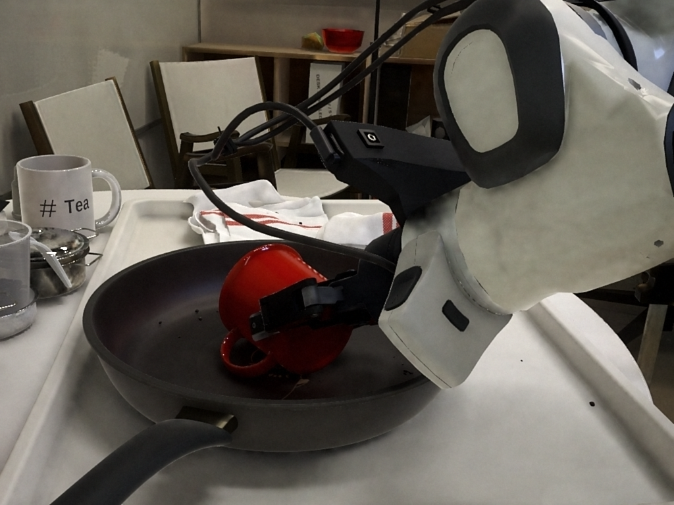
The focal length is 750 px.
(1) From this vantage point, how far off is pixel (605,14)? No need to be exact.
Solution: 44 centimeters
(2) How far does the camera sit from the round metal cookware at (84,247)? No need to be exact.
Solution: 77 centimeters
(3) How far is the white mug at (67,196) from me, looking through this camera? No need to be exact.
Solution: 86 centimeters
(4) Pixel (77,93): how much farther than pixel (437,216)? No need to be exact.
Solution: 139 centimeters
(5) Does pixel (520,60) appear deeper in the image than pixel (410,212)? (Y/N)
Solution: N
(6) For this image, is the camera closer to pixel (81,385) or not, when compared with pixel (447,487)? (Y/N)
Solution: N
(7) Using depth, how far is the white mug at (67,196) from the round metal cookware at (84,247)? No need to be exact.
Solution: 12 centimeters
